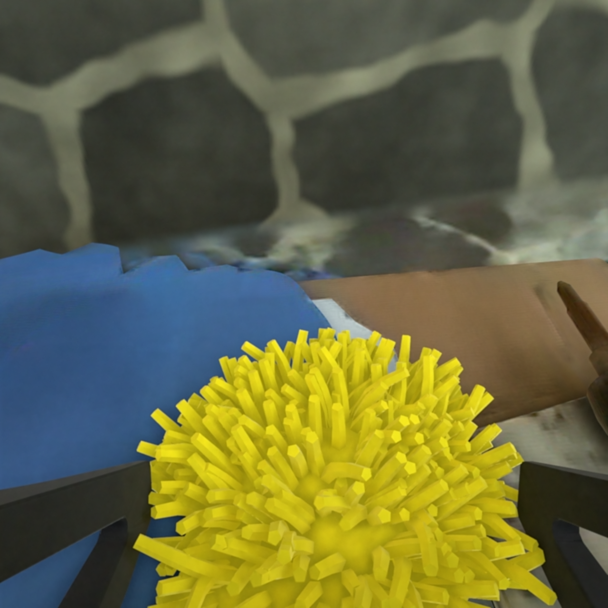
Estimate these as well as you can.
point column 259, row 417 lateral offset from jaws - left by 1.9 cm
claw alignment to point column 584, row 413 - right by 8.3 cm and up by 0.5 cm
sideways and up-down TCP shift to point column 533, row 49 - right by 13.8 cm and up by 18.0 cm
tool tip to point column 259, row 417 along axis - 0.7 cm
fingers-to-point column 259, row 417 vertical offset, tool frame - up by 1.5 cm
point column 533, row 49 ahead of fingertips along the gripper's axis - 19.7 cm
axial distance tip to point column 584, row 413 - 3.5 cm
